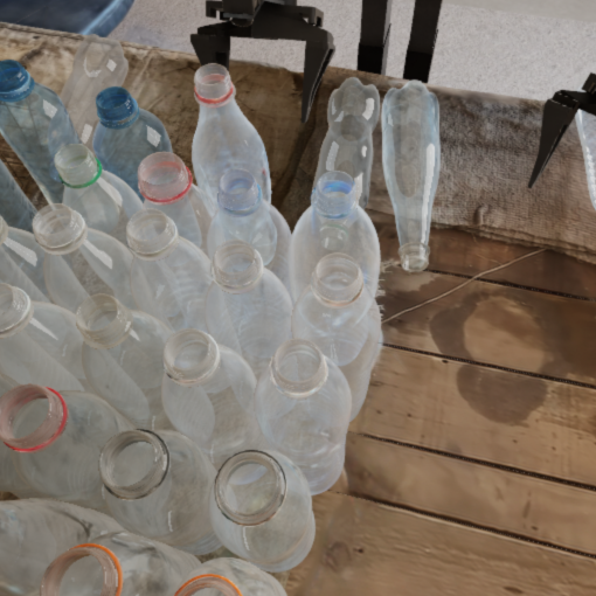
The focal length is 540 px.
Which is closest to the camera between the surface at (498, 227) and the standing bottle near (163, 475)?
A. the surface at (498, 227)
B. the standing bottle near (163, 475)
Answer:
B
Determine whether the surface at (586, 275) or the surface at (543, 547) is closer to the camera.
A. the surface at (543, 547)
B. the surface at (586, 275)
Answer:
A
How far are the surface at (417, 64) and the standing bottle near (163, 475) from each other?
A. 99.3 centimeters
B. 159.9 centimeters
C. 61.7 centimeters
Answer:
A
In three-dimensional space, how far apart are the surface at (552, 536) and the surface at (551, 396)?
A. 1.2 centimeters
B. 5.5 centimeters
C. 2.5 centimeters
D. 12.1 centimeters
Answer:
D
